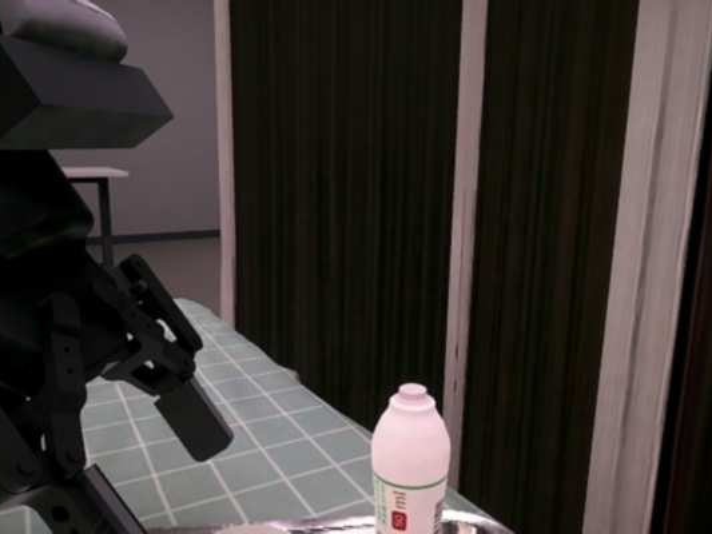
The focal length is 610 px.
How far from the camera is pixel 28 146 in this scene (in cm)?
21.0

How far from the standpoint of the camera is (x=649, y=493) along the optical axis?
0.461 m

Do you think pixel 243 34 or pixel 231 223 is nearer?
pixel 243 34

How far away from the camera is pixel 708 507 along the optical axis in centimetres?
45.8

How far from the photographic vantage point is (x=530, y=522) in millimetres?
676

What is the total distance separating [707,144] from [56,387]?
421mm

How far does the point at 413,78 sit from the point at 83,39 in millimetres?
766

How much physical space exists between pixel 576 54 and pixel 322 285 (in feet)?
2.114

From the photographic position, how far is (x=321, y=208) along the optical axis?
1078mm

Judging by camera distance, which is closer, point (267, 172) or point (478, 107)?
point (478, 107)

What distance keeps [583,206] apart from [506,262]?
215 millimetres

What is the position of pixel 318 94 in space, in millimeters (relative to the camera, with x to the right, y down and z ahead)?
(-63, -295, 1041)

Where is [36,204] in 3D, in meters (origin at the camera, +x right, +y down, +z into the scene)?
(-0.118, -0.023, 0.229)

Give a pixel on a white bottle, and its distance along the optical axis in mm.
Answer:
[421,461], 255 mm

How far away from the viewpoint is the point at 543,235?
0.645 meters

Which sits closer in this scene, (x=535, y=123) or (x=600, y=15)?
(x=600, y=15)

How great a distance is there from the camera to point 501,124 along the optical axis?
30.86 inches

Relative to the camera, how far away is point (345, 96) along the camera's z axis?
101.4 cm
